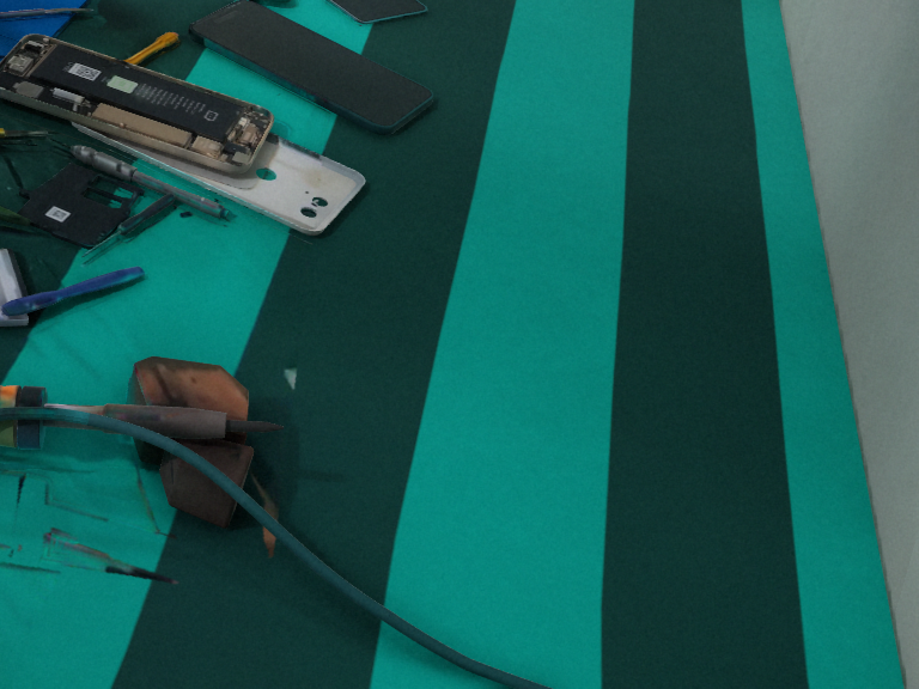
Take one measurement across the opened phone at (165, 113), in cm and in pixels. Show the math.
Real size ≈ 15.5 cm
Edge pixels: (2, 59), (261, 145)
Apparent size = √((261 - 2)² + (145 - 59)²) = 273 px
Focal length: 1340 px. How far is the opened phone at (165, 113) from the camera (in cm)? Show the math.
Distance from the camera = focal length · real size / apparent size = 1340 · 15.5 / 273 = 76.1 cm
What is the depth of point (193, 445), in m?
0.54
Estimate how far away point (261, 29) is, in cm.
87.6
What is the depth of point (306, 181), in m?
0.76
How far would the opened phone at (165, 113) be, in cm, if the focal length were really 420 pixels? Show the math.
Distance from the camera = focal length · real size / apparent size = 420 · 15.5 / 273 = 23.8 cm
